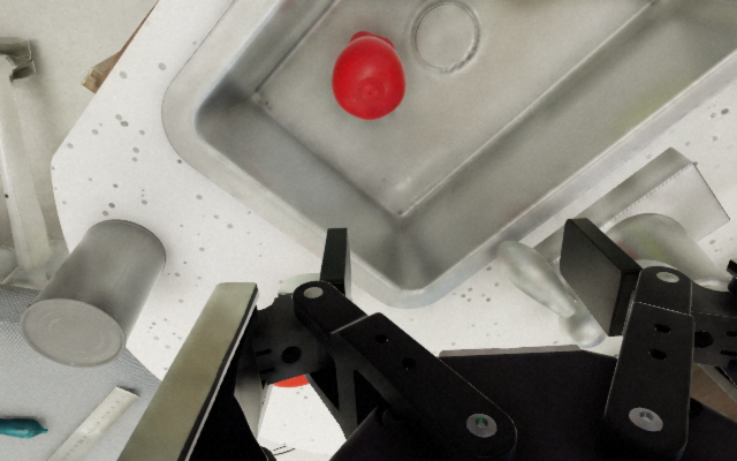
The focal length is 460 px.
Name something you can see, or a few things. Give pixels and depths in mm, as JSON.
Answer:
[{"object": "grey cylinder", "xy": [109, 294], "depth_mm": 202}, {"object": "teal toy chilli pepper", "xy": [15, 427], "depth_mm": 448}, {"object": "ruler", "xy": [91, 424], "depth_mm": 470}, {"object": "red toy bell pepper", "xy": [370, 89], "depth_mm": 228}, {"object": "tap lever", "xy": [534, 284], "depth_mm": 236}]

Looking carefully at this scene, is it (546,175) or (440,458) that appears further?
(546,175)

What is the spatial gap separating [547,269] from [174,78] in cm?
20.0

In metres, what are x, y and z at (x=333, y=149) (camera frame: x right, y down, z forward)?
(-0.023, -0.052, 0.296)

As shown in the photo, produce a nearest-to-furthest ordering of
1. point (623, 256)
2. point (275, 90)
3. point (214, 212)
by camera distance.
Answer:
point (623, 256) < point (214, 212) < point (275, 90)

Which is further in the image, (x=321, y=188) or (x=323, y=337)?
(x=321, y=188)

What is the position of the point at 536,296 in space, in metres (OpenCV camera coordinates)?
(0.088, 0.035, 0.241)

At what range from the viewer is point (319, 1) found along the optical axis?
0.230m

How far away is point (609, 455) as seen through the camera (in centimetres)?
7.3

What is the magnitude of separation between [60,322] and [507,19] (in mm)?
271

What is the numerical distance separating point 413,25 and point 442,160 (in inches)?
3.42

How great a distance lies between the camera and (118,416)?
467mm

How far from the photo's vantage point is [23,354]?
407mm

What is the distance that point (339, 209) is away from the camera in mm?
277

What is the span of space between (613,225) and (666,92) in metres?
0.069

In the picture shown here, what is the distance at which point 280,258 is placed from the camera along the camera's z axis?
0.262 metres

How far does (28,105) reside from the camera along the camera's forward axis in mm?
754

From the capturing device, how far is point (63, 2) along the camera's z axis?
677 mm
